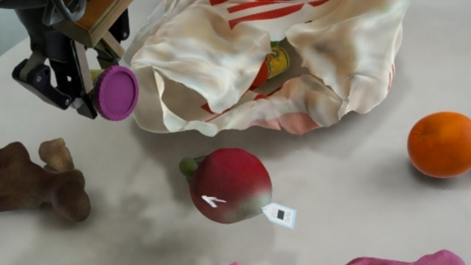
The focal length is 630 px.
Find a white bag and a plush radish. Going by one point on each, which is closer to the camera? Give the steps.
White bag: pixel (343, 74), depth ≈ 72.5 cm
Plush radish: pixel (234, 195), depth ≈ 62.2 cm
Depths: 62.2 < 72.5
Answer: plush radish
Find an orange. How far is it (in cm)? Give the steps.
Pixel: (460, 147)
Edge pixels: (441, 111), (449, 177)
Span in pixels = √((449 − 441)² + (177 − 111)²) = 66 px
Actual span ≈ 7.1 cm
Distance from the camera = focal length × actual span / span in pixels = 630 × 7.1 / 66 = 67.8 cm
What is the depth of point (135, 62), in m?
0.825
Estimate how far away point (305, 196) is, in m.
0.729
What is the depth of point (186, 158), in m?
0.717
